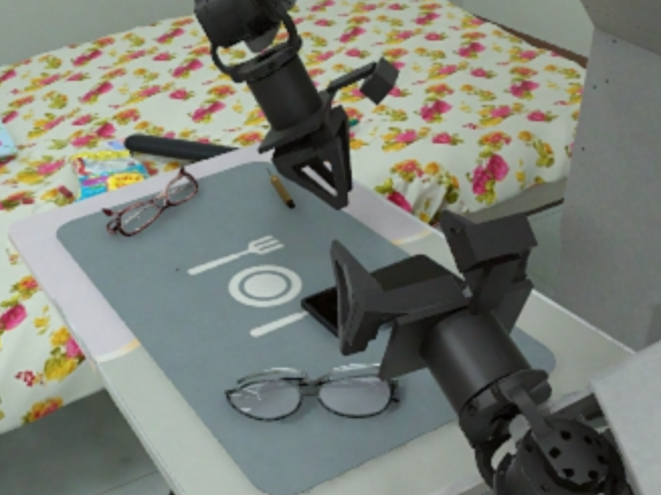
<question>Which sits closer to the camera, the black framed glasses at (281, 394) or the red framed glasses at (138, 211), in this frame?</question>
<answer>the black framed glasses</answer>
<question>please estimate depth for the black cylinder at (152, 142)</question>
<answer>5.0 feet</answer>
<question>Could you figure out which of pixel (569, 69) and pixel (405, 328) is farther away?</question>
<answer>pixel (569, 69)</answer>
<question>Nearer to camera: pixel (73, 100), or pixel (401, 176)?</question>
<answer>pixel (401, 176)</answer>
<question>Looking at this photo, is pixel (476, 25) or pixel (189, 95) farther from where the picture was taken?</question>
<answer>pixel (476, 25)</answer>
